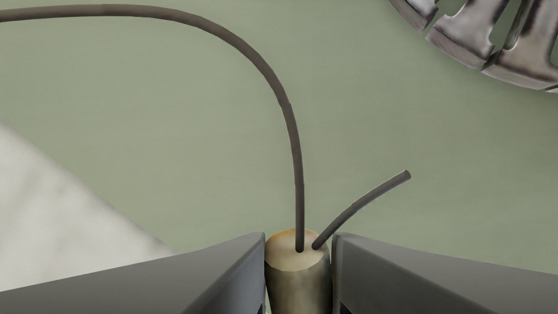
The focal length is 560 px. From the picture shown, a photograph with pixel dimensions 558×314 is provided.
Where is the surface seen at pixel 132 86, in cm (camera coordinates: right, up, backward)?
(-3.9, 1.9, -15.0)

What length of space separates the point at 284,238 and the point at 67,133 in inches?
3.42

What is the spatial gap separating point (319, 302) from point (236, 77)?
0.243ft

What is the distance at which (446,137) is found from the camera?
0.15 meters

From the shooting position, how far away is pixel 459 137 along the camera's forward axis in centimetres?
15.3

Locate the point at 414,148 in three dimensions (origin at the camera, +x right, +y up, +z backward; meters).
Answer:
(0.037, 0.002, -0.154)

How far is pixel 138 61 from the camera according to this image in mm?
147

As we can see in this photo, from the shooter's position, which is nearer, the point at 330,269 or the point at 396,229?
the point at 330,269

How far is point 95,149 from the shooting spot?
156 mm

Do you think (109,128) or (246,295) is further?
(109,128)

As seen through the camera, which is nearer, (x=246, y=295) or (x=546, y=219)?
(x=246, y=295)

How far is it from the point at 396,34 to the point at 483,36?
41 millimetres

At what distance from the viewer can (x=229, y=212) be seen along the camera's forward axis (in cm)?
15.9

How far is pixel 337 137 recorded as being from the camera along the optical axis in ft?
0.51

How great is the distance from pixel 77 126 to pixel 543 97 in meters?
0.13

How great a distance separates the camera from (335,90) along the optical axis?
0.495ft

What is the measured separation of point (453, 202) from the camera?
0.16m

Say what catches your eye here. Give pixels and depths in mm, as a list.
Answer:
- capacitor (300, 270): 89 mm
- grey slotted disc (474, 19): 106 mm
